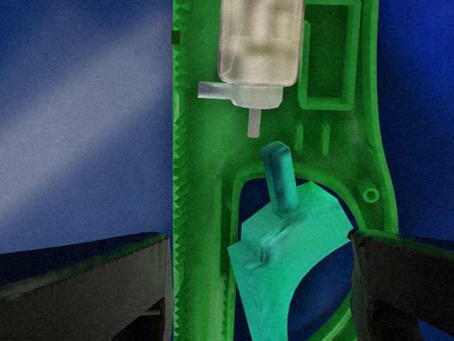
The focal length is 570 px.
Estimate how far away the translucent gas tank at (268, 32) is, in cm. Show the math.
Real size: about 1.4 cm
Opposite edges: (219, 24), (302, 38)
Size in the image = sqrt((302 - 219)^2 + (38 - 24)^2) = 84 px
Distance = focal length * real size / size in the image = 570 * 1.4 / 84 = 9.5 cm
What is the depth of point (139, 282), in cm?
6.4
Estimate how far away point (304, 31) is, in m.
0.099
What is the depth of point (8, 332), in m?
0.031
